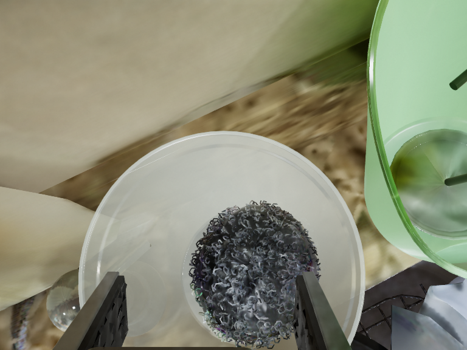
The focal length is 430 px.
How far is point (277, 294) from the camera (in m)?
0.228
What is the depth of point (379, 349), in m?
0.301
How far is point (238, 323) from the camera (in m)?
0.227
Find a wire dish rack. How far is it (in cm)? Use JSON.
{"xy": [419, 301], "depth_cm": 44.8}
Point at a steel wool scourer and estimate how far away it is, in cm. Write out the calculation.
Location: (248, 298)
Endpoints: (219, 338), (283, 210)
Apparent span = sqrt((283 - 219)^2 + (338 - 210)^2) = 143 px
Physical span ≈ 8.1 cm
Depth = focal length * physical span / apparent span = 430 * 8.1 / 143 = 24.4 cm
